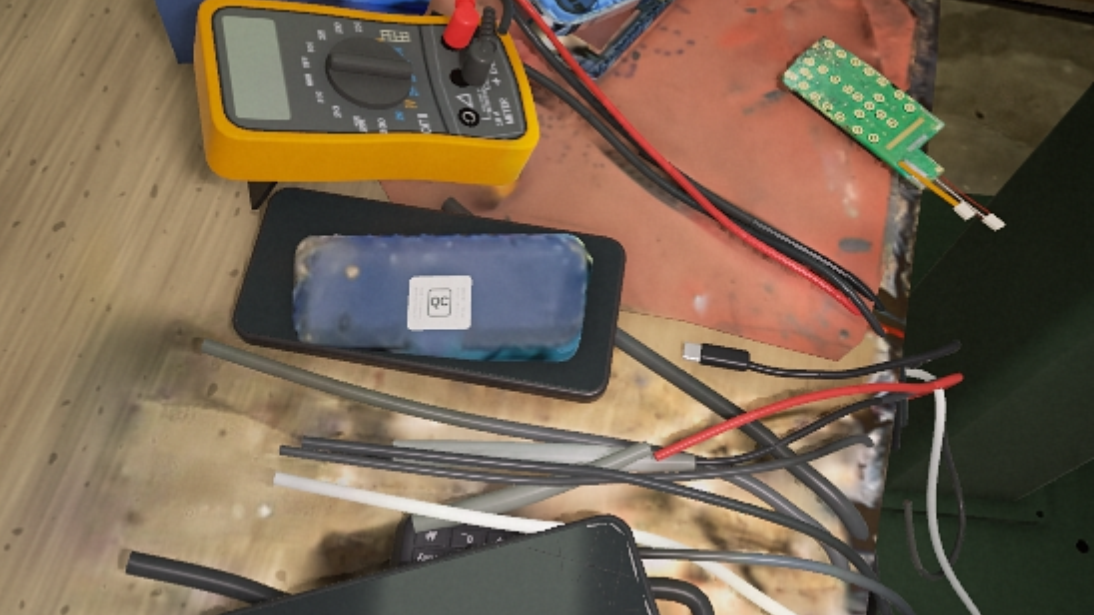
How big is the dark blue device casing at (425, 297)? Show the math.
Physical size ≈ 12.5 cm
Opposite edges: (293, 297), (586, 297)
Apparent size = 586 - 293 = 293 px
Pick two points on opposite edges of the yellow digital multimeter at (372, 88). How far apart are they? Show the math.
Physical size ≈ 14.9 cm
Opposite edges: (199, 110), (524, 69)
Apparent size = √((524 - 199)² + (110 - 69)²) = 328 px
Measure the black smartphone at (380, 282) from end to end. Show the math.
Physical size ≈ 16.4 cm
Opposite edges: (249, 259), (616, 324)
Apparent size = √((616 - 249)² + (324 - 259)²) = 373 px
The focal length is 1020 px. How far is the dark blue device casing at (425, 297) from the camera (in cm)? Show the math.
Depth = focal length × physical size / apparent size = 1020 × 12.5 / 293 = 43.5 cm
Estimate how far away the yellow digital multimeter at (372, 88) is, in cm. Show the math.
Depth = focal length × physical size / apparent size = 1020 × 14.9 / 328 = 46.3 cm
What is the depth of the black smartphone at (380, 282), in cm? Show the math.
Depth = focal length × physical size / apparent size = 1020 × 16.4 / 373 = 44.8 cm
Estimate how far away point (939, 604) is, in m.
0.910
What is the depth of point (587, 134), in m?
0.493
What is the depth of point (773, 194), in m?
0.476
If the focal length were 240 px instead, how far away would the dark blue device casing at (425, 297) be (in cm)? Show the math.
Depth = focal length × physical size / apparent size = 240 × 12.5 / 293 = 10.2 cm
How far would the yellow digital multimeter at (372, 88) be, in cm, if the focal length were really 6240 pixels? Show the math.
Depth = focal length × physical size / apparent size = 6240 × 14.9 / 328 = 283.5 cm
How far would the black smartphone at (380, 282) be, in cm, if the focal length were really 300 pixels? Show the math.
Depth = focal length × physical size / apparent size = 300 × 16.4 / 373 = 13.2 cm
